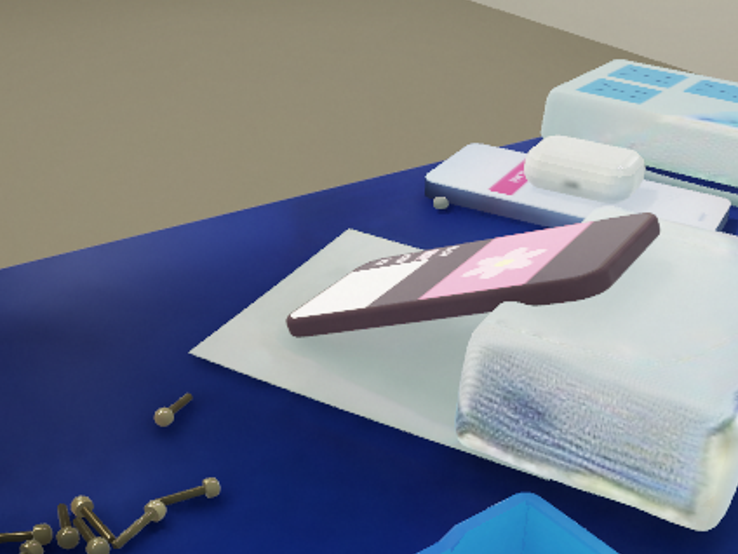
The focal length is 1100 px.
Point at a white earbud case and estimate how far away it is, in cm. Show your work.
Position in the image: (576, 176)
Opposite edges: (525, 157), (642, 181)
Size in the image = √((642 - 525)² + (181 - 157)²) = 119 px
True size ≈ 6.0 cm
Depth = focal length · true size / size in the image = 1100 · 6.0 / 119 = 55.5 cm
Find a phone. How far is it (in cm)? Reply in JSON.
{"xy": [570, 267], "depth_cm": 36.5}
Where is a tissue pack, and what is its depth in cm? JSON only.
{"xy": [653, 368], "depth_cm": 34.0}
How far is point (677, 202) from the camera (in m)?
0.559
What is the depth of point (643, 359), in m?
0.343
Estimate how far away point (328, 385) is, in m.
0.401
